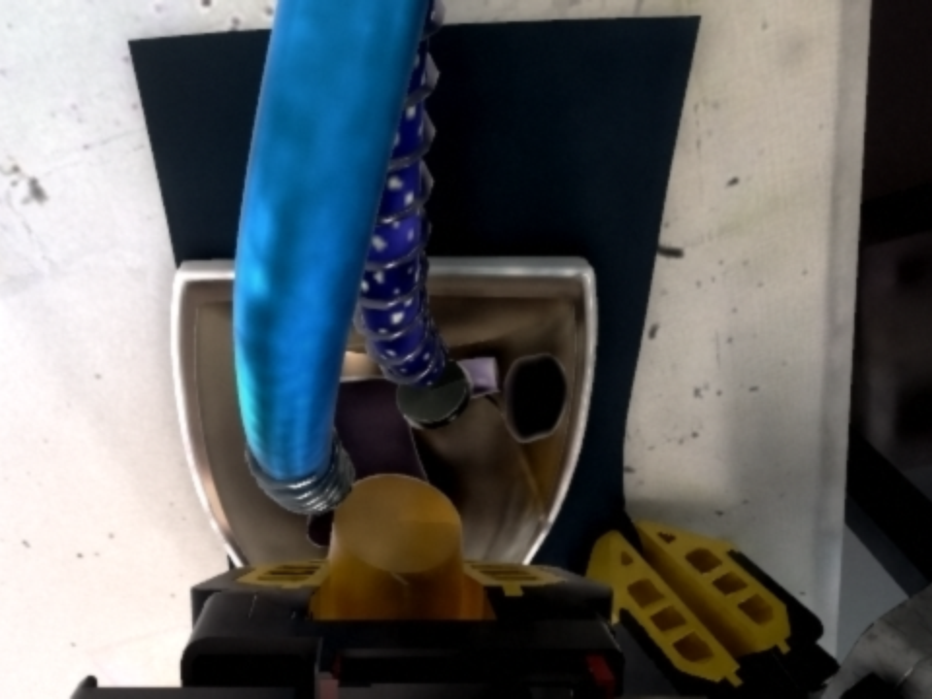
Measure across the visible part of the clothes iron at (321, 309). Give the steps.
Actual size: about 13.5 cm
Opposite edges: (170, 309), (596, 309)
Apparent size = 596 - 170 = 426 px
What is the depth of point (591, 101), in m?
0.202
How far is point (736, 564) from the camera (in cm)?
25.5
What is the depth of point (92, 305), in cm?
23.4
